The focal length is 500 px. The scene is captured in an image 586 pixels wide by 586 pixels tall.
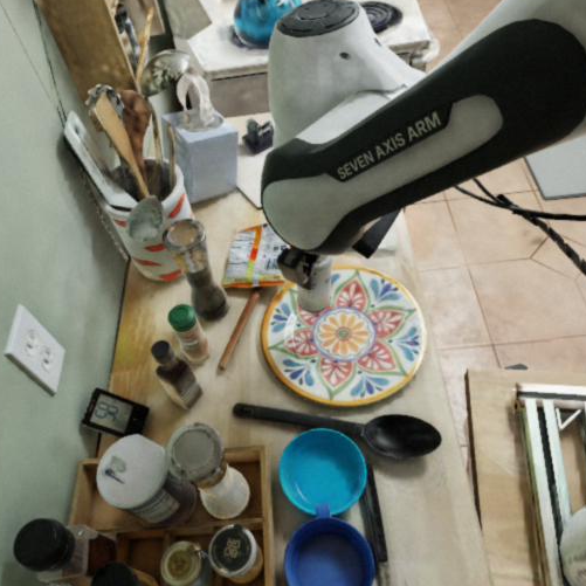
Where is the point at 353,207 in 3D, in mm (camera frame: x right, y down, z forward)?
(42, -59, 356)

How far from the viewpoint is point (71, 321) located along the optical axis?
71.7 cm

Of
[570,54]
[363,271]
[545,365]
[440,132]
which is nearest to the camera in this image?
[570,54]

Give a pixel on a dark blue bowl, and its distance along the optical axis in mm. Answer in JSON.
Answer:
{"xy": [315, 570], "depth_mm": 619}

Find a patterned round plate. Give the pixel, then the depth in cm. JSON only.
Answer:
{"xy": [372, 367], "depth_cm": 77.9}

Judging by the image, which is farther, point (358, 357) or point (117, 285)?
point (117, 285)

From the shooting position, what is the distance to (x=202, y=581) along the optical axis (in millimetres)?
563

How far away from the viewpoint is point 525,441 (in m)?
0.75

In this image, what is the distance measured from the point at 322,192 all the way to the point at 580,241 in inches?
80.46

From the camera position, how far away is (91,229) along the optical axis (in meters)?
0.82

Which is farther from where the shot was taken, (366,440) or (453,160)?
(366,440)

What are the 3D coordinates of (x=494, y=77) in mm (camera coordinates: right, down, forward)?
(93, -100, 248)

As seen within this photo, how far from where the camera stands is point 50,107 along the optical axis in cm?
73.0

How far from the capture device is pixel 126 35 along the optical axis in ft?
2.96

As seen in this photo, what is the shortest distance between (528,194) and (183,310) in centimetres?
195.7

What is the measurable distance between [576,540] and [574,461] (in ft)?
0.51

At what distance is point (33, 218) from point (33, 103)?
0.535 ft

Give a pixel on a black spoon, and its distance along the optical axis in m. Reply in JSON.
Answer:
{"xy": [379, 432], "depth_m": 0.719}

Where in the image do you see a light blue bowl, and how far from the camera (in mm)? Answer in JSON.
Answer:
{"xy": [314, 454], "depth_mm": 706}

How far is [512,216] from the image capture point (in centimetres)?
217.8

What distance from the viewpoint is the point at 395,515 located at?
655mm
